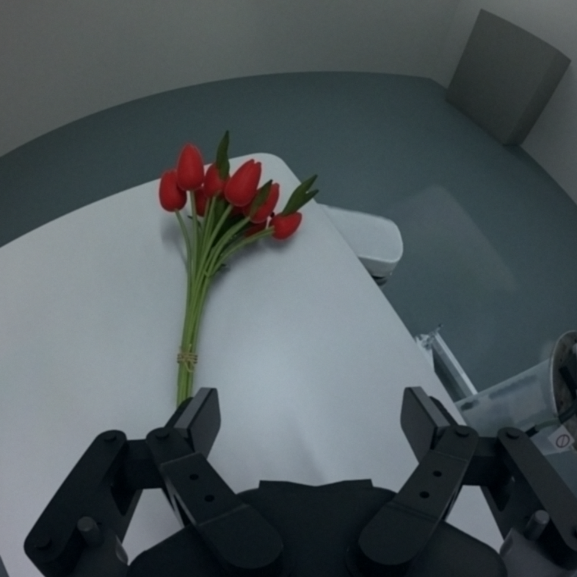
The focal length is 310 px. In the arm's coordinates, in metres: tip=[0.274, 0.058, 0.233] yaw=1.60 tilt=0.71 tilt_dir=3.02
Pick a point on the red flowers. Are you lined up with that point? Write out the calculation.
Red flowers: pixel (218, 194)
Spot straight below the gripper: (285, 433)
Offset right in the image ≈ -0.087 m
Offset up in the image ≈ 0.231 m
Image right, in the arm's axes = (cos(yaw), sin(yaw)) = (cos(1.60), sin(1.60)) = (-0.029, 1.000)
Image up, in the arm's axes = (-sin(yaw), cos(yaw)) = (-1.000, -0.029)
Move = offset right * image right + offset up * image up = -0.087 * (-0.029, 1.000) + 0.231 * (-1.000, -0.029) = (-0.228, -0.094) m
Goal = tip + move = (0.274, 0.058) + (-0.228, -0.094) = (0.046, -0.036) m
Distance to move = sqrt((-0.228)^2 + (-0.094)^2) = 0.247 m
Lined up (within 0.02 m)? 0.247 >= 0.02, so no
